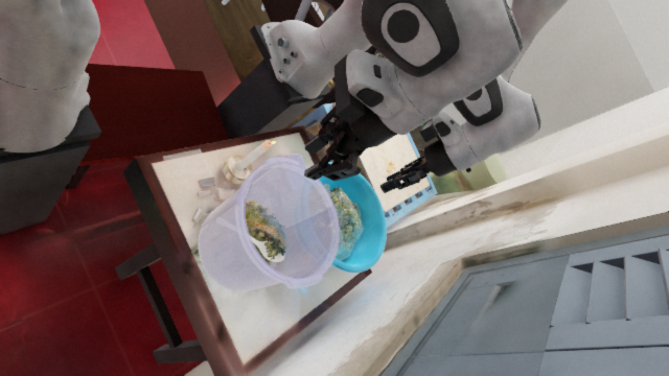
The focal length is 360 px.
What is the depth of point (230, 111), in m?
1.09
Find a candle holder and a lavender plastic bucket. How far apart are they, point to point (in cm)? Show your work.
Candle holder: at (237, 168), depth ≈ 72.1 cm
Lavender plastic bucket: at (304, 202), depth ≈ 68.5 cm
Difference across the image ≈ 15.0 cm
Depth difference = 72.1 − 68.5 = 3.6 cm
Total distance = √(difference across the image² + depth difference²) = √(15.0² + 3.6²) = 15.4 cm
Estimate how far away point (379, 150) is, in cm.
138.4
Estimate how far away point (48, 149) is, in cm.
53.4
